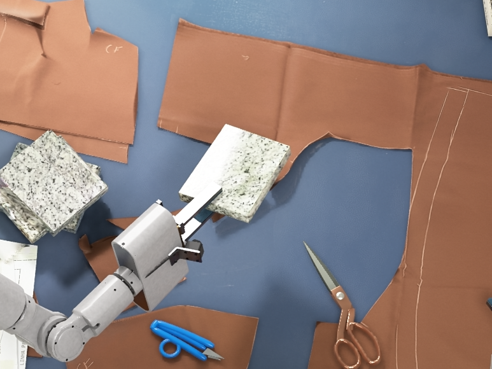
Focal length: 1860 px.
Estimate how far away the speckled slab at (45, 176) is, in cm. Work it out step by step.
Physical size ≈ 13.9 cm
Edges: (21, 152), (82, 213)
Apparent size = √((82 − 21)² + (213 − 152)²) = 86 px
Depth = focal length × physical size ÷ apparent size = 1860 × 13.9 ÷ 86 = 300.6 cm
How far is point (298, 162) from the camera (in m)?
2.99
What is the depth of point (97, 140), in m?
3.00
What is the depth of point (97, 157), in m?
2.99
